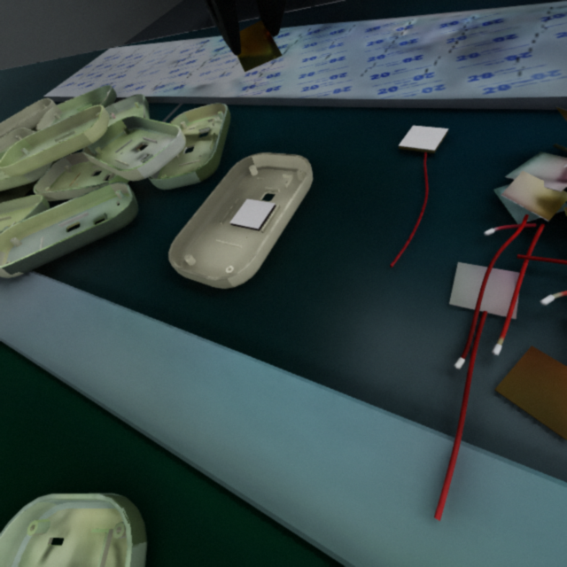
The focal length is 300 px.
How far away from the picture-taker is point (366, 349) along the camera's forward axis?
0.390 ft

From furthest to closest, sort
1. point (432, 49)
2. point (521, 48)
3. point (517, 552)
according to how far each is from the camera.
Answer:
point (432, 49) → point (521, 48) → point (517, 552)

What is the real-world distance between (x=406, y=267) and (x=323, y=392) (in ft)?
0.224

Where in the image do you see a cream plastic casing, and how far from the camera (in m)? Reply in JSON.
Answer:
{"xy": [220, 249], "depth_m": 0.170}

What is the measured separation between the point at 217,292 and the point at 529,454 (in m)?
0.133

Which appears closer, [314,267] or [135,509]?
[135,509]

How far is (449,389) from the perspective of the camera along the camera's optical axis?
4.08 inches

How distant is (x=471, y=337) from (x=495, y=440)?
0.108ft

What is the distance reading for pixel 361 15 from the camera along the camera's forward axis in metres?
0.317

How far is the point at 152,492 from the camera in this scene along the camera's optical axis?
110 mm

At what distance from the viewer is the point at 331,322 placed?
129 mm

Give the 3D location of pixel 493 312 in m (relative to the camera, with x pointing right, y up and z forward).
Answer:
(0.078, -0.011, 0.112)

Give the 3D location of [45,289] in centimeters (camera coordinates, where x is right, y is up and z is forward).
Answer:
(-14.0, -0.3, 17.8)

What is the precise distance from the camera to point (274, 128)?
23.4 cm

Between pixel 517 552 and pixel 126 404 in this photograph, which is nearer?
pixel 517 552

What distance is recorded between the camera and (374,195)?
0.165m

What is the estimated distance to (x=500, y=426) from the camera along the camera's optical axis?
94 mm

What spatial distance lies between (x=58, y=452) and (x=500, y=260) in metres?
0.203
